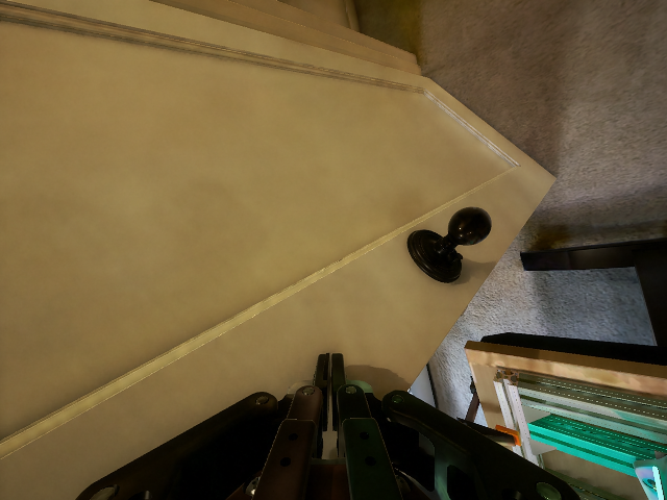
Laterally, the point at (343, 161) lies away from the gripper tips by 1.5 centimetres to the right.
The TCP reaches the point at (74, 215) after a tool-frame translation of 16.8 centimetres to the left, 9.4 centimetres up and 1.6 centimetres forward.
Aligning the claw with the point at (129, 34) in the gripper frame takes 24.7 centimetres to the left and 33.0 centimetres up.
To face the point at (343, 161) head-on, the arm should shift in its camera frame up.
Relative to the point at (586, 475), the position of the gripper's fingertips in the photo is higher.
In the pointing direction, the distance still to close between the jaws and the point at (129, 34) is 16.6 centimetres.
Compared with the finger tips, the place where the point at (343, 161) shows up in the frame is higher.
